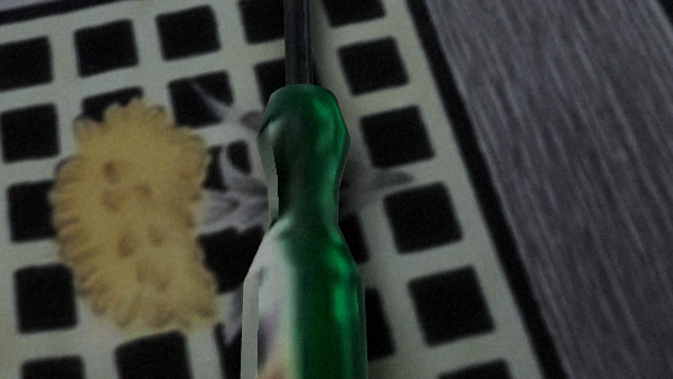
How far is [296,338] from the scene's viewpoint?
0.346ft

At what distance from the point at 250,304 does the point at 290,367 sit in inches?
0.58

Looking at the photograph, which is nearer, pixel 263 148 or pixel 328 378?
pixel 328 378

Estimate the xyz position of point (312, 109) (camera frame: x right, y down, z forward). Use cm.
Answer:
(-0.5, -1.6, 12.6)

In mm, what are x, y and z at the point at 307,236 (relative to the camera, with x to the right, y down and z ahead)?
(-5, 9, 116)

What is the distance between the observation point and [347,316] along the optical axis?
110 mm

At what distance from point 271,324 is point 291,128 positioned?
0.039m

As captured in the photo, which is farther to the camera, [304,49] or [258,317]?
[304,49]

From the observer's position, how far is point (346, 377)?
0.106 m

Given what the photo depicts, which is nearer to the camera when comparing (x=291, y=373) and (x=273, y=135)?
(x=291, y=373)

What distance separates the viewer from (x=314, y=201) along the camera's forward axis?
12.0 cm

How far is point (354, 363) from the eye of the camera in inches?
4.25

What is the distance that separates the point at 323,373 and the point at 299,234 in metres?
0.026

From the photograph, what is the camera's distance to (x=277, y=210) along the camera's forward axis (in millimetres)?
121

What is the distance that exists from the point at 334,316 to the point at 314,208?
2.2cm

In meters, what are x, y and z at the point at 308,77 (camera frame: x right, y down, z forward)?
(-0.006, -0.025, 0.139)

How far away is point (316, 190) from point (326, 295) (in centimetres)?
2.2

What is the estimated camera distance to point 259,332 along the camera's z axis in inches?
4.27

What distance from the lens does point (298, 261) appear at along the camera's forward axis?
0.111 m

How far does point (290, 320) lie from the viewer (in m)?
0.107
